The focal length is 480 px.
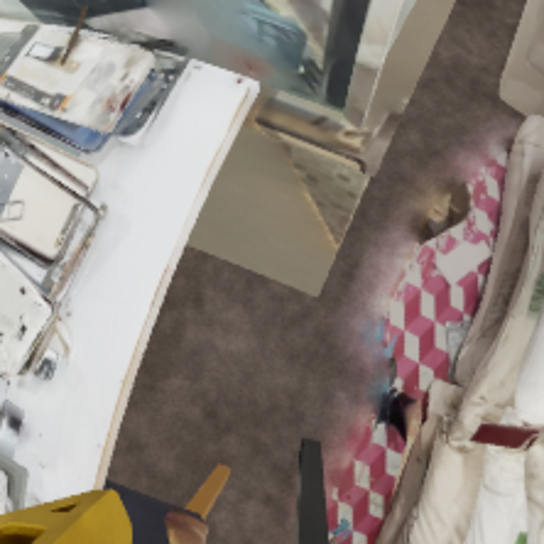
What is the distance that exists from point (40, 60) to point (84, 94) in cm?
6.7

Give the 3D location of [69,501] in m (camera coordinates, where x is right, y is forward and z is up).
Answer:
(-0.042, 0.082, -0.043)

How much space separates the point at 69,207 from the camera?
350mm

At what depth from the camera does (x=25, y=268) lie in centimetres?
35.2

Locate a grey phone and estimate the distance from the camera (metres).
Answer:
(136, 123), 0.350 metres

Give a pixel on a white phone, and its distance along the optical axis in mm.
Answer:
(106, 77), 345 mm

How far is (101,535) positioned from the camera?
80 millimetres

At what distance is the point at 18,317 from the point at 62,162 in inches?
4.86

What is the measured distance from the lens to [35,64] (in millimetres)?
353

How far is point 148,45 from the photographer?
1.188 ft

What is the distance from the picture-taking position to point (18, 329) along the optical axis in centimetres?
33.8

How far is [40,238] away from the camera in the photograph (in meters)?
0.351

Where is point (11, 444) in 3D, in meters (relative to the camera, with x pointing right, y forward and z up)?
(-0.233, 0.354, -0.136)

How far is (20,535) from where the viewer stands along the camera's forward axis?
71 mm

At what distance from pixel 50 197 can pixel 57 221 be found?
0.022m
